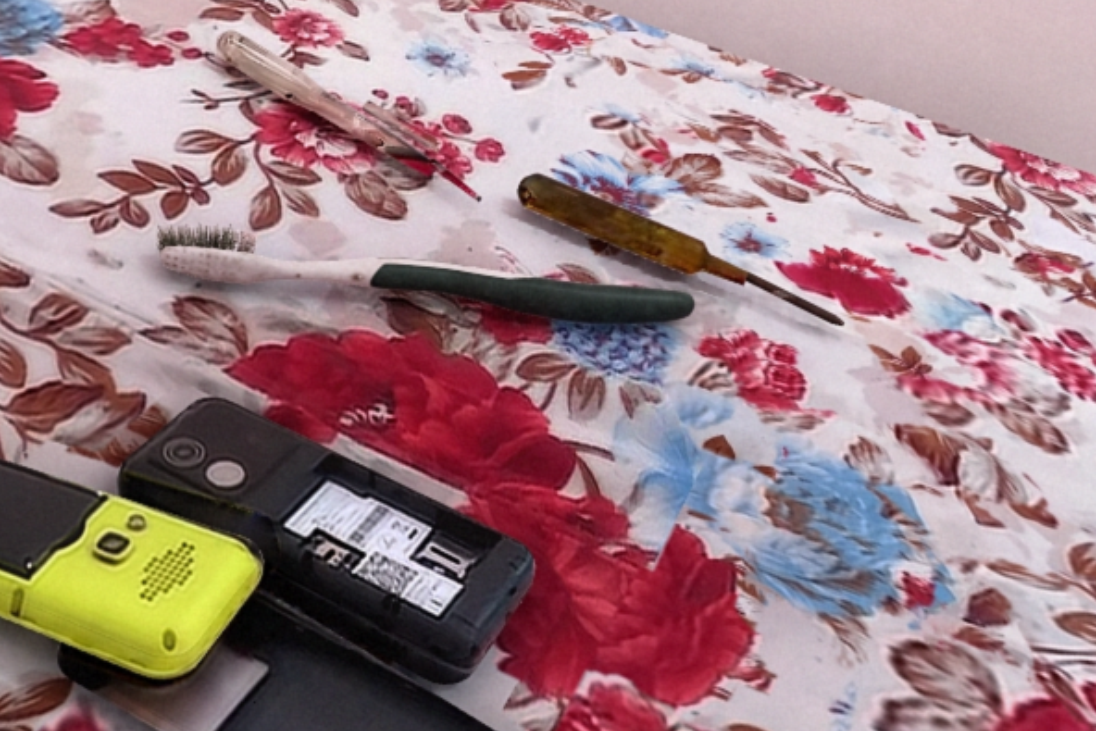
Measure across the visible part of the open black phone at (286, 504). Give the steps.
Real size ≈ 11.0 cm
Opposite edges: (158, 431), (503, 628)
Size in pixels = √((503 - 158)² + (628 - 431)²) = 397 px
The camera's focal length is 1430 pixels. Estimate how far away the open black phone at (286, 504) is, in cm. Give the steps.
Distance from the camera = focal length · real size / size in pixels = 1430 · 11.0 / 397 = 39.6 cm
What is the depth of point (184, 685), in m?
0.332
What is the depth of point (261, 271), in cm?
47.5
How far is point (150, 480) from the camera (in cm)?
38.2
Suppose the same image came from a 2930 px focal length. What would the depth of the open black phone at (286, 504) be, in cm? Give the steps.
Distance from the camera = focal length · real size / size in pixels = 2930 · 11.0 / 397 = 81.2 cm
